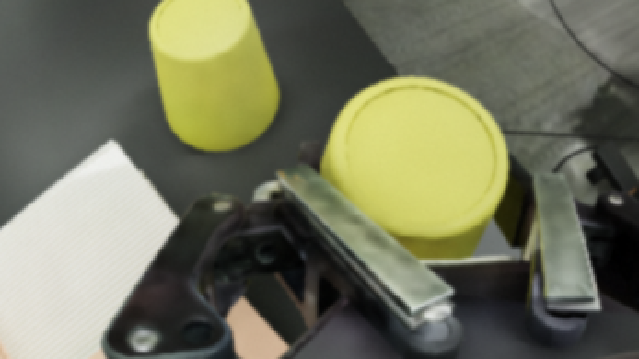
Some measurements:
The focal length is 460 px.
Fingertips to the yellow cup at (218, 30), what's the distance in cm? Just the number. Answer: 11.8
